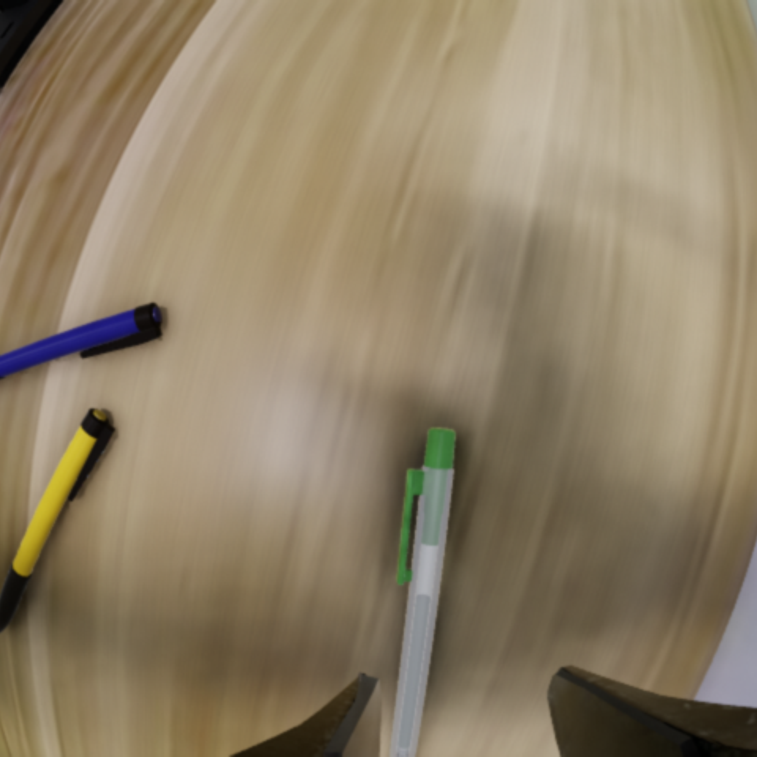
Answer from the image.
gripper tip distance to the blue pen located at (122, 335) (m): 0.155
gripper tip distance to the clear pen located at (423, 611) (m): 0.049
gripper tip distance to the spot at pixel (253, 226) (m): 0.157
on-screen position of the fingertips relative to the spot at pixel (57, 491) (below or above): below
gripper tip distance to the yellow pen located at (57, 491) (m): 0.160
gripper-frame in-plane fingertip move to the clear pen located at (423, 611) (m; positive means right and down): [-0.009, 0.023]
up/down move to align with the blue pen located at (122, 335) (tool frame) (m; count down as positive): -0.064
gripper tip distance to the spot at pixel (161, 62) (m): 0.268
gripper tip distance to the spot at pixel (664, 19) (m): 0.310
